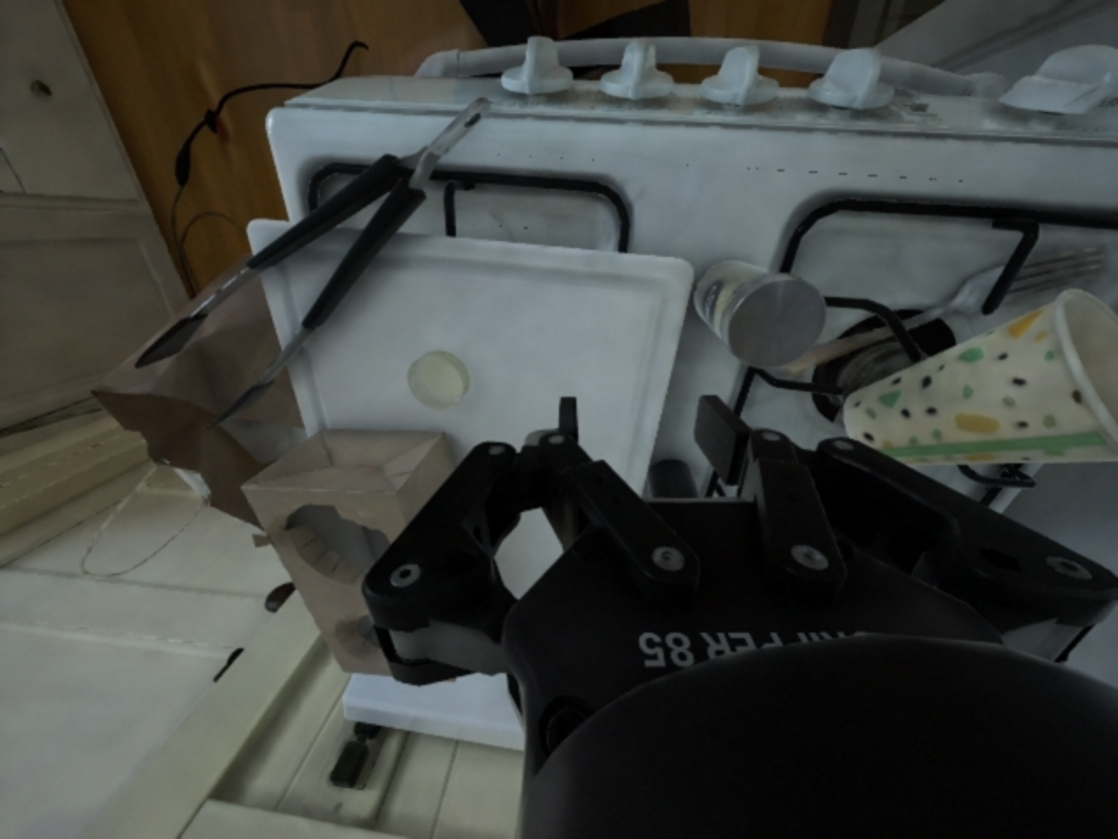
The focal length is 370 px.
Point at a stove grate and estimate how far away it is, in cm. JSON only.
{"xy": [1012, 270], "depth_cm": 21.2}
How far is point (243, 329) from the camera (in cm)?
45.8
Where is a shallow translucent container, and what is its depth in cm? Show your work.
Pixel: (444, 380)
Endpoints: (417, 358), (461, 401)
Apparent size = √((461 - 417)² + (401 - 358)²) = 62 px
Physical size ≈ 4.4 cm
Distance = focal length × physical size / apparent size = 370 × 4.4 / 62 = 26.3 cm
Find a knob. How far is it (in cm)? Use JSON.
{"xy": [1052, 90], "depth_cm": 22.5}
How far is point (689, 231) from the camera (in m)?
0.25
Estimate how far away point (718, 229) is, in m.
0.24
